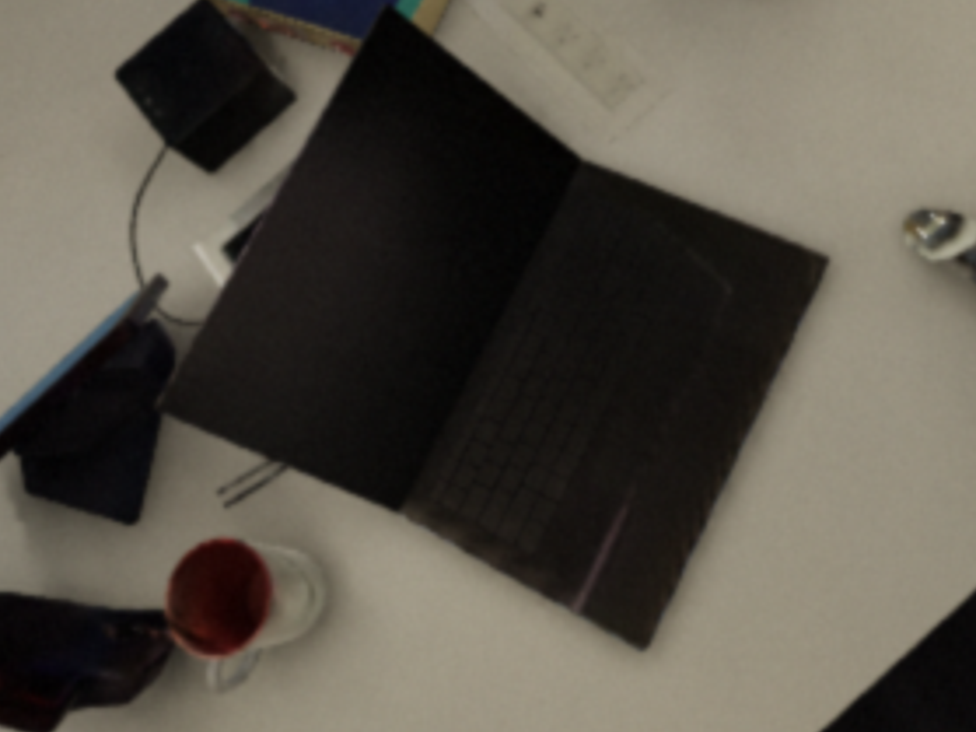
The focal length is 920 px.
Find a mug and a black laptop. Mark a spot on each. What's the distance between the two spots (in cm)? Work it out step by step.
Mug: pixel (229, 621), depth ≈ 74.9 cm
Black laptop: pixel (442, 278), depth ≈ 75.6 cm
Offset across the image ≈ 32.7 cm
Depth offset = 75.6 − 74.9 = 0.7 cm
Straight-line distance = √(offset across the image² + depth offset²) = √(32.7² + 0.7²) = 32.7 cm
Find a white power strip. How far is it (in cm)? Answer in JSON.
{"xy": [599, 50], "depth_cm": 85.4}
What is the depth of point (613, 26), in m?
0.858
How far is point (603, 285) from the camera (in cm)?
77.9
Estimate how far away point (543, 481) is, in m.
0.747
